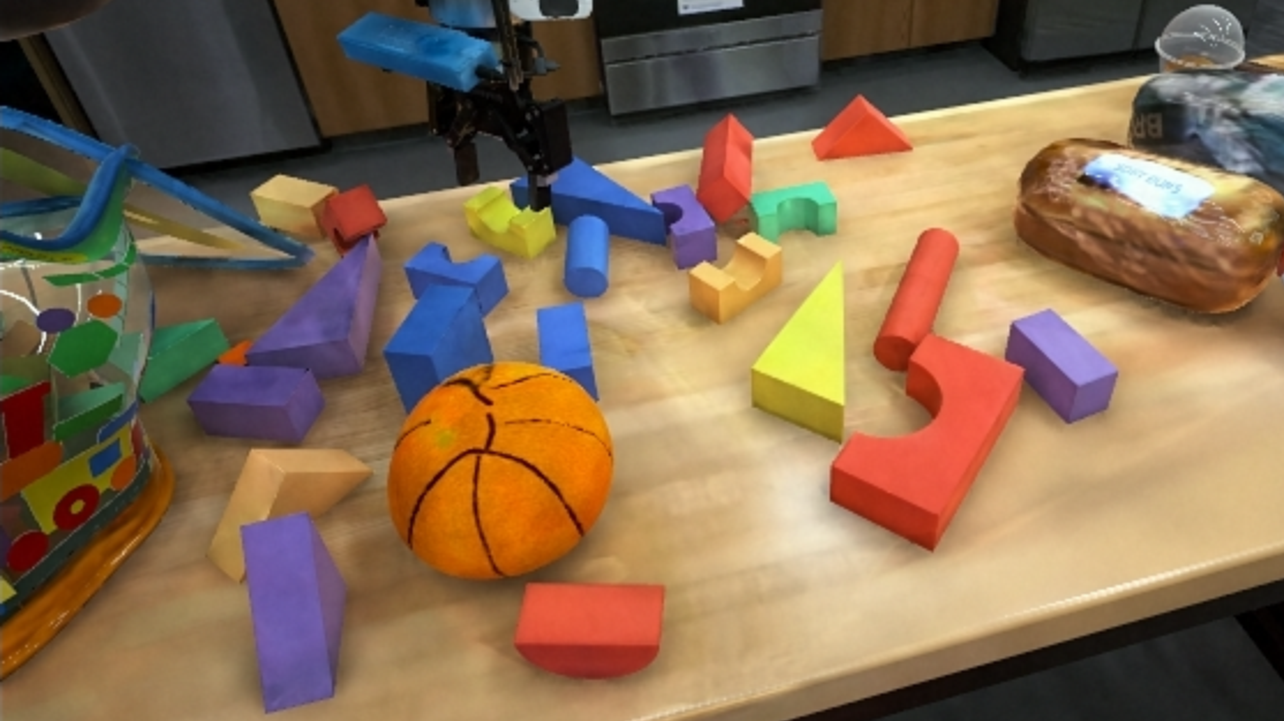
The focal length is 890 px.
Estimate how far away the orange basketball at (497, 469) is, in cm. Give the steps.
Physical span ≈ 12.9 cm
Opposite edges: (390, 469), (612, 469)
Span in the image = 612 - 390 = 222 px
Distance = focal length · physical span / span in the image = 890 · 12.9 / 222 = 51.7 cm
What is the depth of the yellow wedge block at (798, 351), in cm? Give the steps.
Physical span ≈ 5.7 cm
Opposite edges: (765, 351), (843, 351)
Span in the image = 843 - 765 = 78 px
Distance = focal length · physical span / span in the image = 890 · 5.7 / 78 = 65.0 cm
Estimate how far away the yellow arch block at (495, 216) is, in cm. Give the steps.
Physical span ≈ 9.0 cm
Opposite edges: (463, 203), (555, 240)
Span in the image = √((555 - 463)² + (240 - 203)²) = 99 px
Distance = focal length · physical span / span in the image = 890 · 9.0 / 99 = 80.9 cm
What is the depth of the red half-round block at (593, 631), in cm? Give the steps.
Physical span ≈ 7.9 cm
Opposite edges: (516, 631), (661, 631)
Span in the image = 661 - 516 = 145 px
Distance = focal length · physical span / span in the image = 890 · 7.9 / 145 = 48.5 cm
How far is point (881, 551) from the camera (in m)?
0.56
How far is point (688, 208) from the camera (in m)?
0.81
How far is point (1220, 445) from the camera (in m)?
0.62
